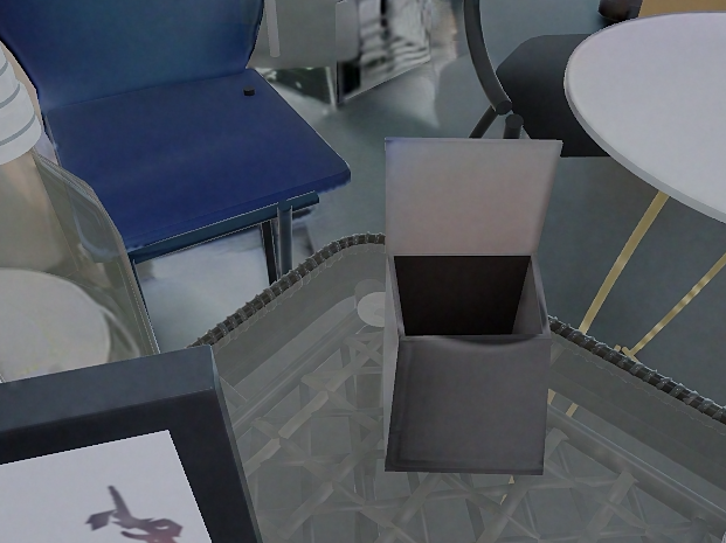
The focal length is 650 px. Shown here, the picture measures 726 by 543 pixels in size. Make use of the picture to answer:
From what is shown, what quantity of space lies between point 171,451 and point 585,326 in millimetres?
698

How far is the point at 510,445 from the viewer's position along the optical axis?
1.103ft

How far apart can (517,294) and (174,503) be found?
0.743ft

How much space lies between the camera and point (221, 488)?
179 millimetres

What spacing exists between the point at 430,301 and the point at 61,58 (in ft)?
2.904

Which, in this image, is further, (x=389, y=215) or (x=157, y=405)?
(x=389, y=215)

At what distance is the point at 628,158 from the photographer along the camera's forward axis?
560 millimetres

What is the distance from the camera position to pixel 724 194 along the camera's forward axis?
1.711 feet

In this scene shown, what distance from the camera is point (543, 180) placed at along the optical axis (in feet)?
0.999

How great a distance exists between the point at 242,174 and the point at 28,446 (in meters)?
0.764

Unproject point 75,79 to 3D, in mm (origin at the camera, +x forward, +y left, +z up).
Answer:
(1028, 454, 303)

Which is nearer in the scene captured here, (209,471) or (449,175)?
(209,471)

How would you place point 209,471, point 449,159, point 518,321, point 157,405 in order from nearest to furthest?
1. point 157,405
2. point 209,471
3. point 449,159
4. point 518,321

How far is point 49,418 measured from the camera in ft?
0.479

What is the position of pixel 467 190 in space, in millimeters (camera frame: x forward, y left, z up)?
(308, -49, 38)

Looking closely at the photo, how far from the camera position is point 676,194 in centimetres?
52.9

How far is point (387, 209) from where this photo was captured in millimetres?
315
